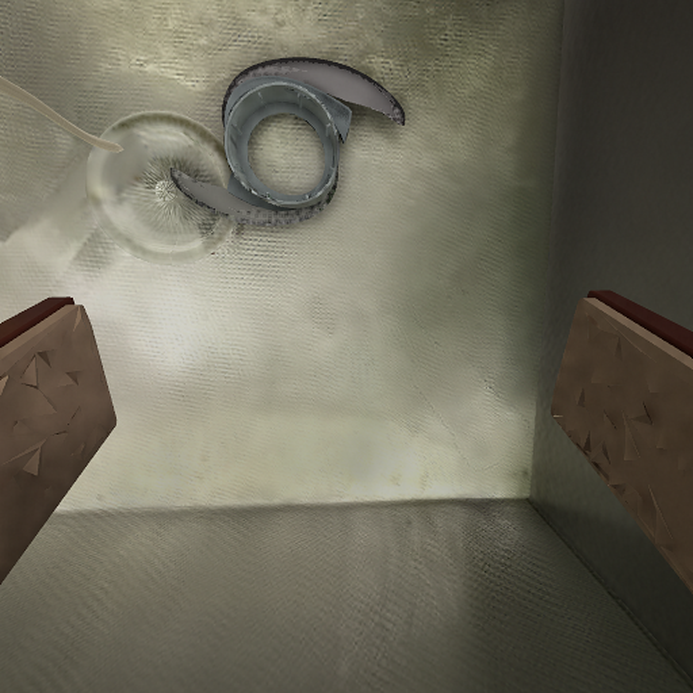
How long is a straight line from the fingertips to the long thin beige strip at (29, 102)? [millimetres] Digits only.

193

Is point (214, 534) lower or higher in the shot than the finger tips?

lower

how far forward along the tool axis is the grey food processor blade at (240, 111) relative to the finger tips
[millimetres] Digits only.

207

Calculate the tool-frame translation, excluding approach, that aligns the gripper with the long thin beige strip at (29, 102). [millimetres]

left by 122 / up by 45

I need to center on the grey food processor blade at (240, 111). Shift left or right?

left

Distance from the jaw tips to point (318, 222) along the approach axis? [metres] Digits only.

0.212

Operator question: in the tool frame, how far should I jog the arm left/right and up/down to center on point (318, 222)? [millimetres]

left by 8 / down by 16

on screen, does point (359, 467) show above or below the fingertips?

below

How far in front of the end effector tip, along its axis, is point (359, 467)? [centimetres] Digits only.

16.5

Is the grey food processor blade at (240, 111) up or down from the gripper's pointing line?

up

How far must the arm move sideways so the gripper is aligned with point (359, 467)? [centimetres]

right by 1.7

